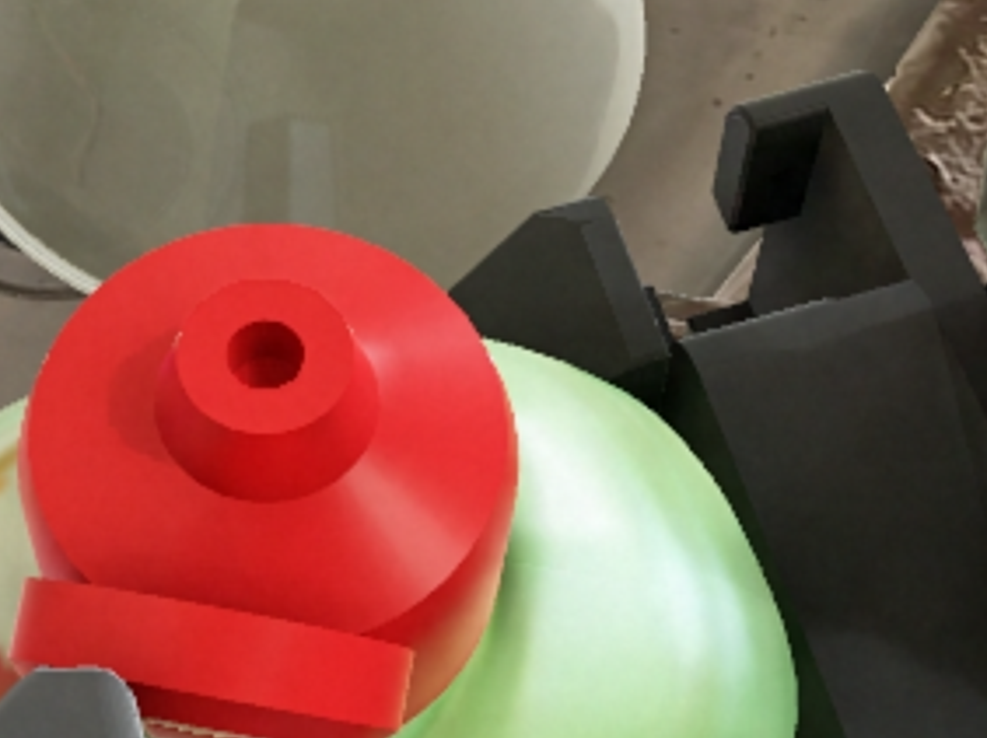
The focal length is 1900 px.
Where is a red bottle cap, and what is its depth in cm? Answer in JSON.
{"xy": [222, 568], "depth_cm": 9.8}
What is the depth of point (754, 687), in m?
0.137
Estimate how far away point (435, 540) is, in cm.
10.0
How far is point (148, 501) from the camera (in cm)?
9.9
